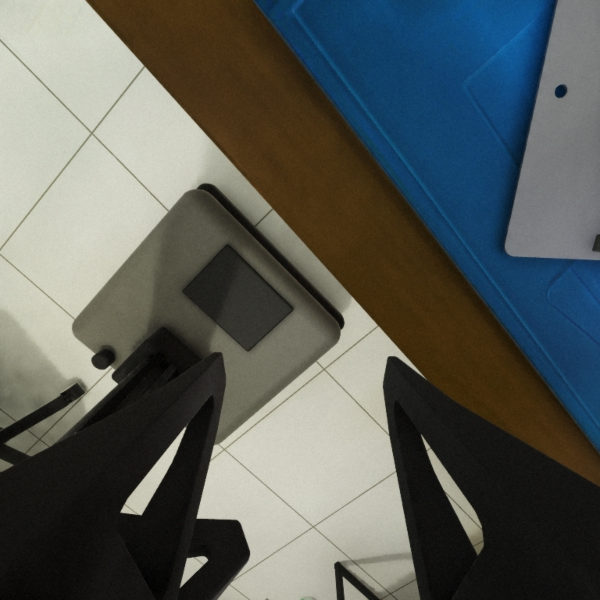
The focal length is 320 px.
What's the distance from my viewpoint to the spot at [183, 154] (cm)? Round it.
81 cm

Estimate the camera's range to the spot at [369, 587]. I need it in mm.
1221 mm

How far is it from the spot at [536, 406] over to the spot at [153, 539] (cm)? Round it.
18 cm

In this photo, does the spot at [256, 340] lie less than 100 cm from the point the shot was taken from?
yes

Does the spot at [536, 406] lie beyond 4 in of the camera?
yes

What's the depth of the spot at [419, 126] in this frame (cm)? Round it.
13 cm

